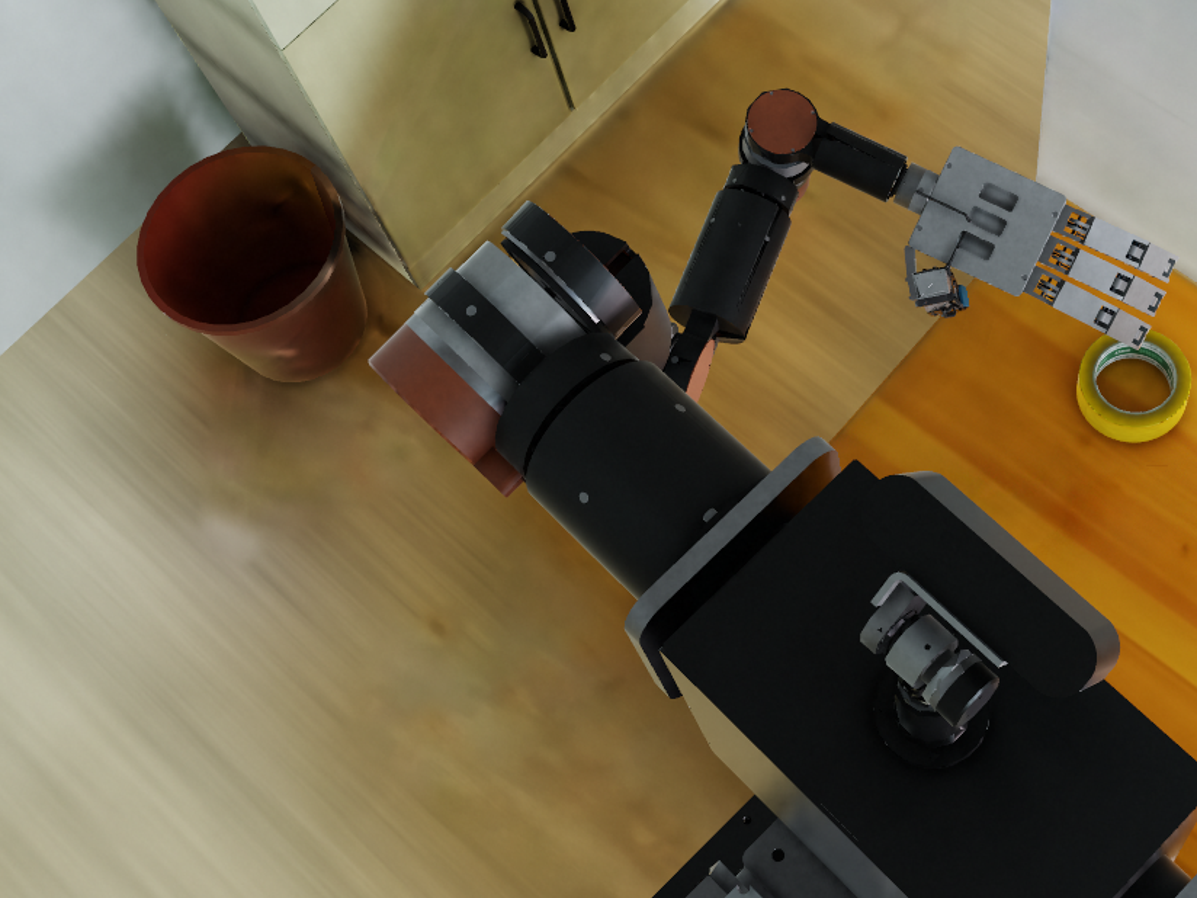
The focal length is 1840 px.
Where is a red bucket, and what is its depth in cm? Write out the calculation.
Pixel: (217, 243)
Edge pixels: (161, 192), (367, 317)
Apparent size = √((367 - 161)² + (317 - 192)²) = 241 px
True size ≈ 34.6 cm
Distance from the camera = focal length × true size / apparent size = 1840 × 34.6 / 241 = 264.2 cm
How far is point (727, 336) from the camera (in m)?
1.706
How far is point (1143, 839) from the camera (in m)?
1.091
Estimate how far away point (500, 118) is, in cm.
270.7
